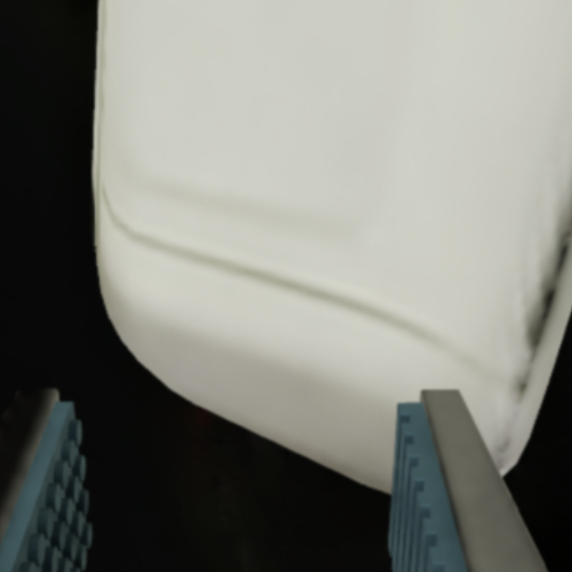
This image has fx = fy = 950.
Prompt: Compute the depth of pixel column 474, row 440 in camera coordinates. I need it in centimeters.
Response: Somewhere near 10.6 centimetres.

Prompt: Does pixel column 264, row 243 appear closer to the camera than pixel column 538, row 165 in this picture? Yes or no?
Response: no

Prompt: Camera-to-pixel column 348, row 92 range? I need it in centimeters.
Response: Close to 13.9 centimetres.

Prompt: Is pixel column 248, row 285 at less than 7 centimetres from the camera? Yes or no?
Response: no

Prompt: What distance is pixel column 119, row 288 from the camera at? I need it in centimeters.
Response: 18.1 centimetres, roughly.

